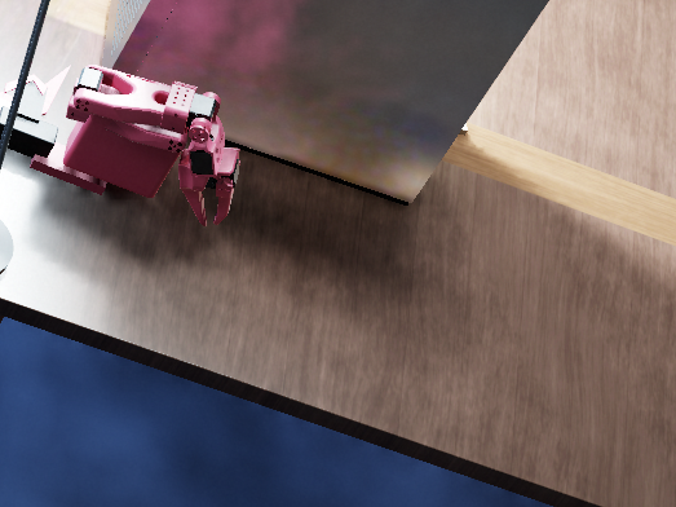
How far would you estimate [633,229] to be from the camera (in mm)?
4874

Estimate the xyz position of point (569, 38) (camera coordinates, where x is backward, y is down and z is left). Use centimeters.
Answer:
(-504.7, -27.8, -29.9)

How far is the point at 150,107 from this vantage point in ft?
14.554

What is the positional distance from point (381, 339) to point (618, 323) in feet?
1.119

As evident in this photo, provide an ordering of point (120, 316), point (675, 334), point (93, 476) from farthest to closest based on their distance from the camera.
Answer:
1. point (93, 476)
2. point (675, 334)
3. point (120, 316)

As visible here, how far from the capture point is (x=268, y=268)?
4.576 metres

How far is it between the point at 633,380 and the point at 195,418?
0.882 meters

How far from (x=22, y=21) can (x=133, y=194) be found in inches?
10.59

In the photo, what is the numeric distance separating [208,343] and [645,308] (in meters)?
0.622

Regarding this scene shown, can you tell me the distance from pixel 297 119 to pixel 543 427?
46.5cm

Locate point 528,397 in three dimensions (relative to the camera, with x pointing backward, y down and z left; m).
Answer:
(-4.620, 0.170, -0.225)

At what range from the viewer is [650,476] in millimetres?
4623

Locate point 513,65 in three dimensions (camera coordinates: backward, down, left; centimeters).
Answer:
(-497.1, -23.9, -22.4)

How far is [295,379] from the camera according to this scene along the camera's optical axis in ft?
14.716

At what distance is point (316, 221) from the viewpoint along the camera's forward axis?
4.655m

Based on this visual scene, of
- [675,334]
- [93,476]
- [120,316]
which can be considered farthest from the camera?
[93,476]

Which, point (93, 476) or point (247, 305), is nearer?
point (247, 305)

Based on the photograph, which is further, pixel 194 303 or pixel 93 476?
pixel 93 476

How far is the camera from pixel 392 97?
4.593 metres

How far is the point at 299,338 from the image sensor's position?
452.8cm

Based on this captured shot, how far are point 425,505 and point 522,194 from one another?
0.774 metres

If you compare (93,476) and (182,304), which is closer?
(182,304)

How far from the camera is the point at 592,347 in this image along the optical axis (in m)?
4.716
